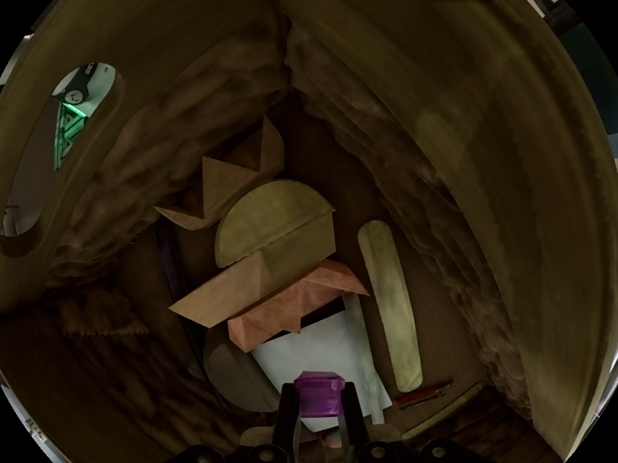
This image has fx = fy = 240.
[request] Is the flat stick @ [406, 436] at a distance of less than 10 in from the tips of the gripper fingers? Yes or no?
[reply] Yes
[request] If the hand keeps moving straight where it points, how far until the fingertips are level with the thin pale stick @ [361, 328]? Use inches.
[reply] 1.0 in
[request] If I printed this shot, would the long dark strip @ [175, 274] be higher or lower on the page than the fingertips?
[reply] Higher
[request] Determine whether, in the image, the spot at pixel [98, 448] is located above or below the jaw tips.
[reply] Below
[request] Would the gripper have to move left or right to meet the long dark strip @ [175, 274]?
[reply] Left
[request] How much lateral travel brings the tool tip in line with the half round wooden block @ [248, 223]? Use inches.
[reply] 1.2 in to the left
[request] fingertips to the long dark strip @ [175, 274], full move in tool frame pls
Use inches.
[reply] 3.2 in to the left; 2.0 in up; 1.2 in forward
